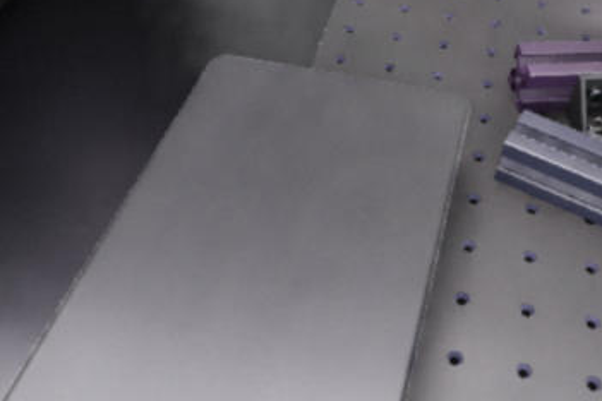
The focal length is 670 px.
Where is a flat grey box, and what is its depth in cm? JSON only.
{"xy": [294, 266], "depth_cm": 22.0}
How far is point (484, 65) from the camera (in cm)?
34.7
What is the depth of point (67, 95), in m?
0.328
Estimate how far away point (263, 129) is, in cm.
25.7
